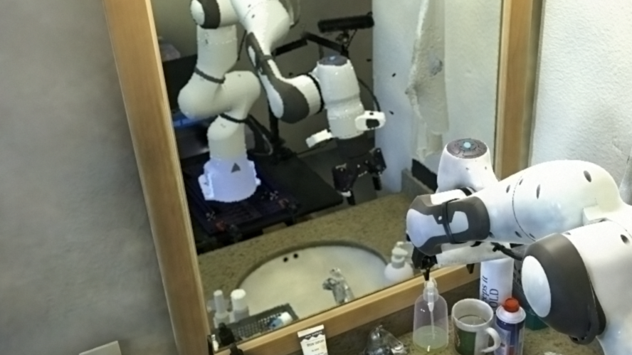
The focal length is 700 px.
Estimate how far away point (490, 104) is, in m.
1.525
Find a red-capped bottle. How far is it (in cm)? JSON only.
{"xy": [509, 348], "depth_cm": 154.1}
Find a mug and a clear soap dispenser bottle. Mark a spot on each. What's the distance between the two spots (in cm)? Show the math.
Mug: at (465, 344), depth ≈ 155.8 cm
Clear soap dispenser bottle: at (433, 320), depth ≈ 155.4 cm
Offset in the image plane ≈ 9.1 cm
Depth offset = 155.8 − 155.4 = 0.4 cm
Total distance = √(offset in the image plane² + depth offset²) = √(9.1² + 0.4²) = 9.1 cm
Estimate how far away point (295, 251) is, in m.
1.424
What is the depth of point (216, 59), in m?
1.182
